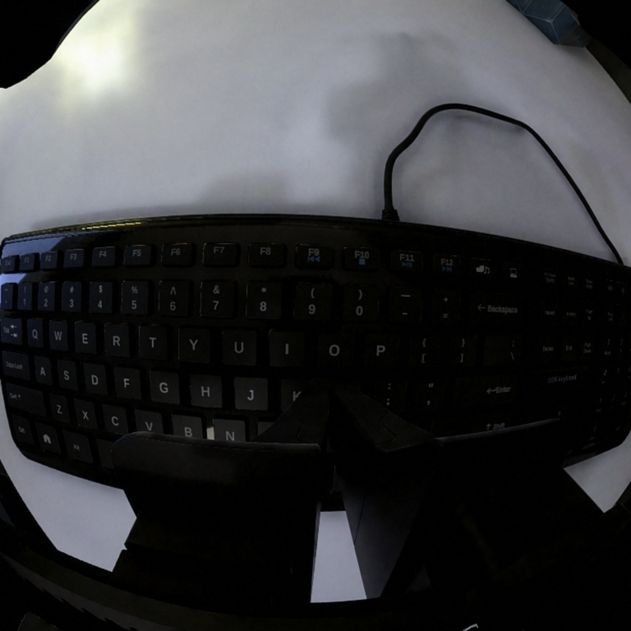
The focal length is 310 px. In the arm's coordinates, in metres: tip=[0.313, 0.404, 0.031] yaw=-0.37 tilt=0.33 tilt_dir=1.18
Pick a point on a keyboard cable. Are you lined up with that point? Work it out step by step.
Keyboard cable: pixel (407, 141)
Going straight down, the gripper lands at: (321, 384)
Error right in the image ≈ 0.041 m
Error up in the image ≈ 0.115 m
Image right, in the arm's axes = (cos(yaw), sin(yaw)) = (cos(-0.37), sin(-0.37)) = (0.932, -0.362)
Image up, in the arm's axes = (-sin(yaw), cos(yaw)) = (0.362, 0.932)
Move = error right × image right + error up × image up = 0.041 × (0.932, -0.362) + 0.115 × (0.362, 0.932) = (0.080, 0.092) m
Target = tip + move = (0.313, 0.404) + (0.080, 0.092) = (0.393, 0.496) m
Length of the move = √(0.080² + 0.092²) = 0.122 m
Lined up (within 0.02 m)? 0.122 ≥ 0.02, so no
